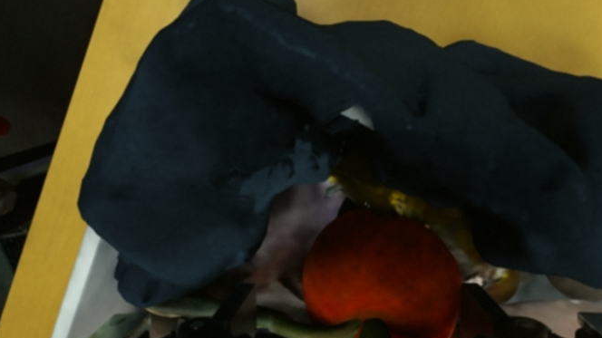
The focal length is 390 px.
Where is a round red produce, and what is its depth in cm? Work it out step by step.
Position in the image: (388, 274)
Endpoints: (304, 262), (456, 319)
Apparent size = √((456 − 304)² + (319 − 262)²) = 162 px
Real size ≈ 6.9 cm
Depth = focal length × real size / apparent size = 390 × 6.9 / 162 = 16.6 cm
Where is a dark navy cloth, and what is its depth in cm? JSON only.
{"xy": [206, 76], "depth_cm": 12.7}
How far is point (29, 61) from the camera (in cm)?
102.5
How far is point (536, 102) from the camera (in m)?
0.178
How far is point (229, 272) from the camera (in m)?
0.216
